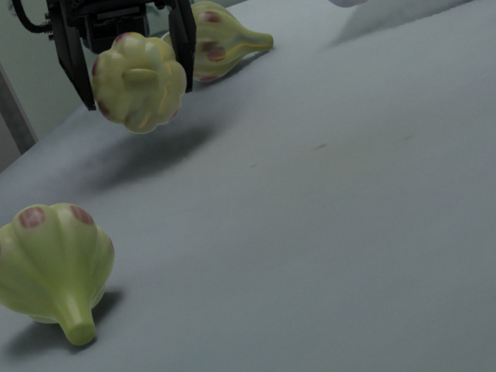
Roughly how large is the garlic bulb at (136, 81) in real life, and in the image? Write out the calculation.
Physical size ~ 6.2 cm
Edges: (115, 39), (159, 124)
Apparent size = sqrt((159 - 115)**2 + (124 - 39)**2) = 96 px
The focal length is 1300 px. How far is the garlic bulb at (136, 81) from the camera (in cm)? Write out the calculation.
Distance from the camera = focal length * physical size / apparent size = 1300 * 6.2 / 96 = 84.0 cm
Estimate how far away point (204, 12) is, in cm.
101.7
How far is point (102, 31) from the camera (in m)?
0.93
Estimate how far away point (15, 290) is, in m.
0.61
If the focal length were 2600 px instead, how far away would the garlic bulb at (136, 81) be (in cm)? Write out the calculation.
Distance from the camera = focal length * physical size / apparent size = 2600 * 6.2 / 96 = 167.9 cm
